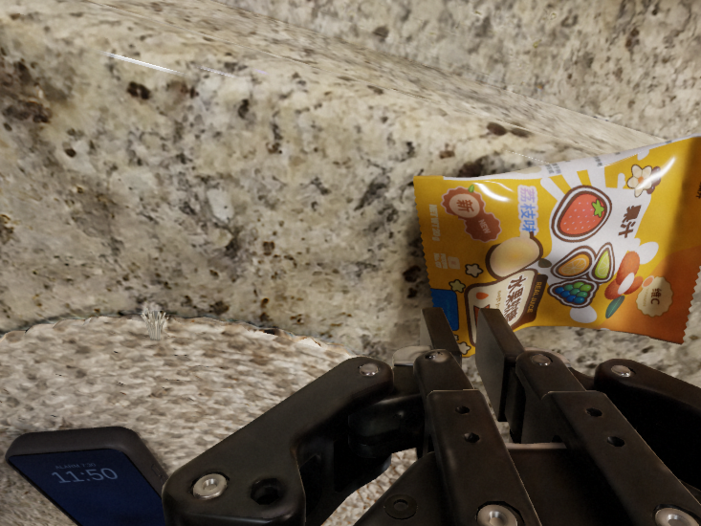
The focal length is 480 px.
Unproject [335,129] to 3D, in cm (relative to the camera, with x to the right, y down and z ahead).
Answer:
(-0.5, -4.8, 17.2)

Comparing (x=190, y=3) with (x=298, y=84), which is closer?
(x=298, y=84)

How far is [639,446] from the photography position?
8.1 centimetres

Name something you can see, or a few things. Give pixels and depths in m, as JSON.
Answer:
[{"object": "candy packet", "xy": [509, 226], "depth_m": 0.172}]

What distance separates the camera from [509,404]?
0.13 metres

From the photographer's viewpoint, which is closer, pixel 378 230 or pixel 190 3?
pixel 378 230

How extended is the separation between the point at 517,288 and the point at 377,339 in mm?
77

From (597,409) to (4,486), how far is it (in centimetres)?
38.4

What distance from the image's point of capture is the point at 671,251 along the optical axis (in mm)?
185

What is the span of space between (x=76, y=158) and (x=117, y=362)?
112mm

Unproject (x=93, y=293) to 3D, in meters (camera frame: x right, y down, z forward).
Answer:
(-0.116, 0.014, 0.226)

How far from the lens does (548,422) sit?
9.9 centimetres

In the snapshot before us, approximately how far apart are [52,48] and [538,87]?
237 mm

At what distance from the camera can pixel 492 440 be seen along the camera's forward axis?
0.08m

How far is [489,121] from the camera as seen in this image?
0.605 feet

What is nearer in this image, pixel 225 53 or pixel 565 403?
pixel 565 403

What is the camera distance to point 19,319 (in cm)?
23.8

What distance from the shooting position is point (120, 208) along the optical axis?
0.20 meters
